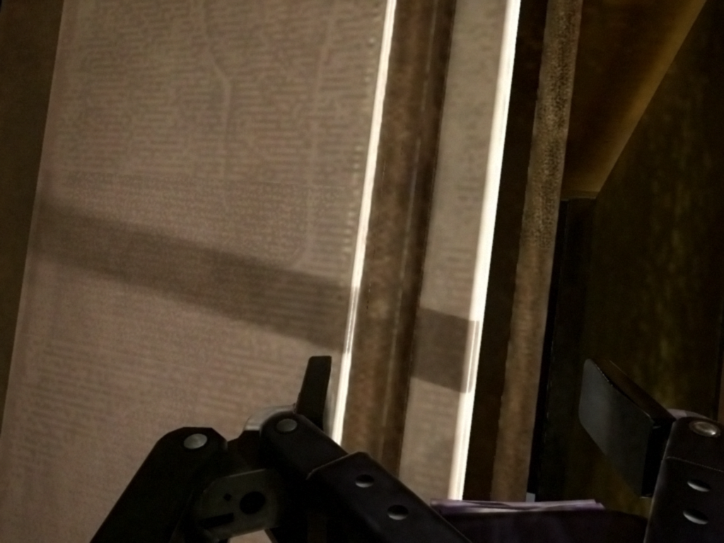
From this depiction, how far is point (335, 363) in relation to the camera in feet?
0.582

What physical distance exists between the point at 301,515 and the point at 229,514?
0.016 meters

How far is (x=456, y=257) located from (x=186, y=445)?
0.335 feet

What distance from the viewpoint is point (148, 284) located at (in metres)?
0.206

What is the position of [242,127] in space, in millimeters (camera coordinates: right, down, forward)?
(-47, -57, 197)

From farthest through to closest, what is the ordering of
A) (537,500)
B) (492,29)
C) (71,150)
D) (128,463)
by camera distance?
(537,500) → (71,150) → (128,463) → (492,29)

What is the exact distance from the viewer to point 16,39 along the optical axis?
43.5cm

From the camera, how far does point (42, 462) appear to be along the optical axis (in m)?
0.218

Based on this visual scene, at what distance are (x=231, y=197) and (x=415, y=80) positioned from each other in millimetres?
83

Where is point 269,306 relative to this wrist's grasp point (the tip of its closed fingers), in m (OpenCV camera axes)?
(-0.065, -0.019, 0.023)

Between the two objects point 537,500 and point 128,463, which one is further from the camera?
point 537,500

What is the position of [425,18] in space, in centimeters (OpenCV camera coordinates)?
(2.3, -9.3, 18.3)

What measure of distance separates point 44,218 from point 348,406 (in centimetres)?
16.6

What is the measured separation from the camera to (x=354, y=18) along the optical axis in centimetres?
18.4

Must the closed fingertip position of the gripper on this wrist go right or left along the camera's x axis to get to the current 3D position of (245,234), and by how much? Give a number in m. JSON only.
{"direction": "left", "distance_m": 0.075}

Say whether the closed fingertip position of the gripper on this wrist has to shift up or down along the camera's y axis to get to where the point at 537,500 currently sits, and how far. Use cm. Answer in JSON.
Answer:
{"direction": "down", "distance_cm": 66.3}

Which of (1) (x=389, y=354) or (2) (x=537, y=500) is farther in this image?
(2) (x=537, y=500)

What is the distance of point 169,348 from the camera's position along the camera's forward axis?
20.0 cm

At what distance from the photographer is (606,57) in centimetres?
75.6

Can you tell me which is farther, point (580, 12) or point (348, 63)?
point (580, 12)

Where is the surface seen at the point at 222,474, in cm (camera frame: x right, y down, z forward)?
(-2.8, 4.1, 10.1)

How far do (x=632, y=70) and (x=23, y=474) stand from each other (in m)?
0.902

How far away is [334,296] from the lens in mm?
179

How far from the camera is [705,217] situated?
48.3 cm

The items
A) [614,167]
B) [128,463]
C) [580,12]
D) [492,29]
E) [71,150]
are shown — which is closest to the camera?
[492,29]

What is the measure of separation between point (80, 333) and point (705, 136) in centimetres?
58.7

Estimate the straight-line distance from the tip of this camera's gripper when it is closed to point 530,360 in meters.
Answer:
0.136
